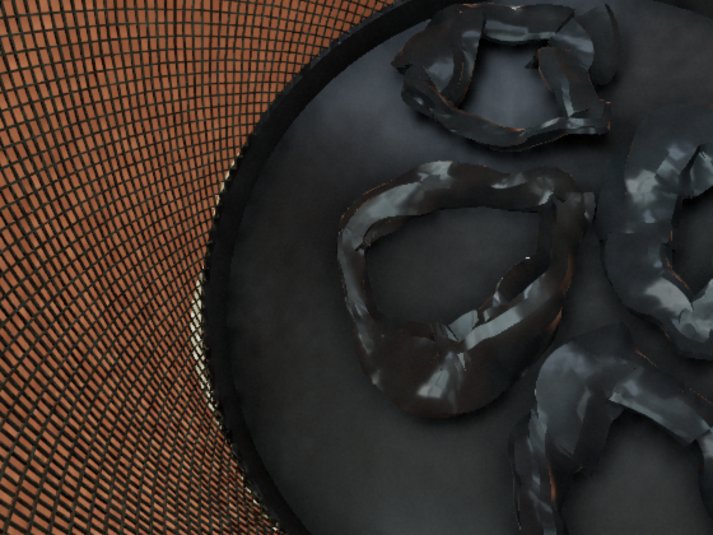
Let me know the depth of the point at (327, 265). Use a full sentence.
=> The point at (327, 265) appears at a camera distance of 0.266 m.
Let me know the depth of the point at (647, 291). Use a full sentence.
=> The point at (647, 291) appears at a camera distance of 0.241 m.
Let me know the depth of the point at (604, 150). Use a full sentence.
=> The point at (604, 150) appears at a camera distance of 0.263 m.
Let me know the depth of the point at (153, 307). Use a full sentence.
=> The point at (153, 307) appears at a camera distance of 0.226 m.
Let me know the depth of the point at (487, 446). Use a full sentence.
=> The point at (487, 446) appears at a camera distance of 0.245 m.
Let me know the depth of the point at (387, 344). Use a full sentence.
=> The point at (387, 344) appears at a camera distance of 0.251 m.
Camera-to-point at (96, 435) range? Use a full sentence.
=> From the lens, the point at (96, 435) is about 0.173 m away.
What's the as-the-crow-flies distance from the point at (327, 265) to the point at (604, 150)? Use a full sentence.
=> Taking depth into account, the point at (327, 265) and the point at (604, 150) are 0.078 m apart.
